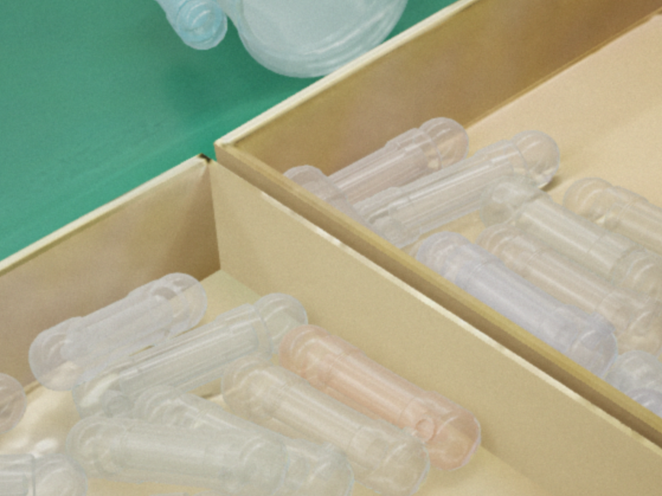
> What's the depth to the surface at column 502, row 94?
1079 millimetres.
> What's the depth to the surface at column 444, row 4?
1192 millimetres.
> What's the depth to the surface at column 238, row 279?
1006 millimetres.
> What's the depth to the surface at column 74, row 142?
1142 millimetres.
> What's the depth to the surface at column 406, row 372?
931 millimetres.
